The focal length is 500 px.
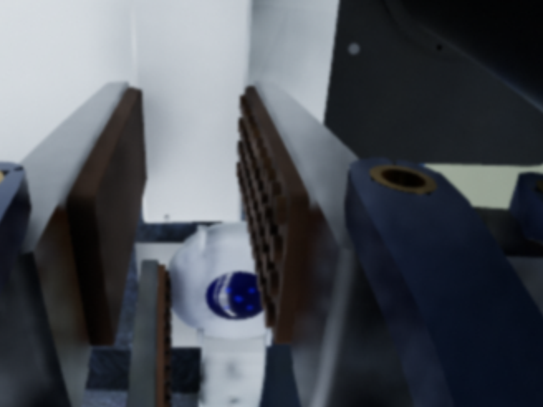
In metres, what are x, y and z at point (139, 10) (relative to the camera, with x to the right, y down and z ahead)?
(-0.022, -0.035, 0.083)

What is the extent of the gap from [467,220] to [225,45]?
66 millimetres

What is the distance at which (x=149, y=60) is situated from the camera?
0.291 feet

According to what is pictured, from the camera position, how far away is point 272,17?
0.473ft

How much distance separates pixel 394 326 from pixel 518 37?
31.6 centimetres

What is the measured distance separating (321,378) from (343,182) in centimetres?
2.0

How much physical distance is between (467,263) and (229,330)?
135mm

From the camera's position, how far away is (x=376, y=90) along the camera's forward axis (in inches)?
21.68

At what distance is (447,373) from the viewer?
0.021 metres

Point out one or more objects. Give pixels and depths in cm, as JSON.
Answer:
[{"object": "white watch strap", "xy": [176, 76], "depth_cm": 9.1}]

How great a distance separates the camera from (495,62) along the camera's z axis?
13.19 inches

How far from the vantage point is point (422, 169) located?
0.147 feet

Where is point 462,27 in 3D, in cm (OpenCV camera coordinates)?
(15.2, -14.4, 36.2)

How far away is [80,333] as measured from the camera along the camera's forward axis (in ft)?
0.165

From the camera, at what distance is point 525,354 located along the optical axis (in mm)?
22
